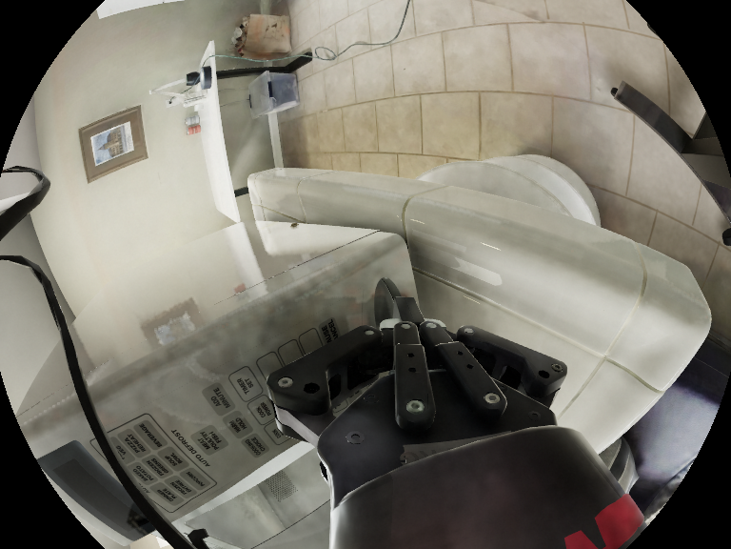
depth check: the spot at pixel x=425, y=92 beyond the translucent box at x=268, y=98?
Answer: no
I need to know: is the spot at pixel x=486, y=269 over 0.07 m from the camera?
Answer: yes
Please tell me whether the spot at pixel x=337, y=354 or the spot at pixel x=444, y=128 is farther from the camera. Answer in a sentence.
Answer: The more distant is the spot at pixel x=444, y=128.
